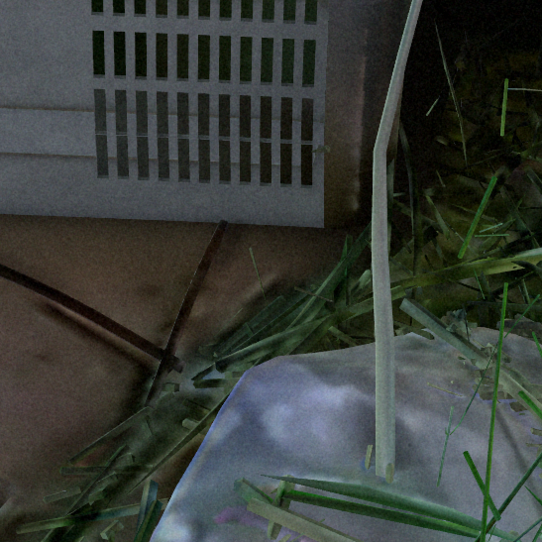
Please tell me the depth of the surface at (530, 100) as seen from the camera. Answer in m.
1.62
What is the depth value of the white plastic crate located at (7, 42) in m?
1.48
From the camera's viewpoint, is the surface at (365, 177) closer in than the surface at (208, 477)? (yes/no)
No
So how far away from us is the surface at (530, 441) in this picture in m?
1.33
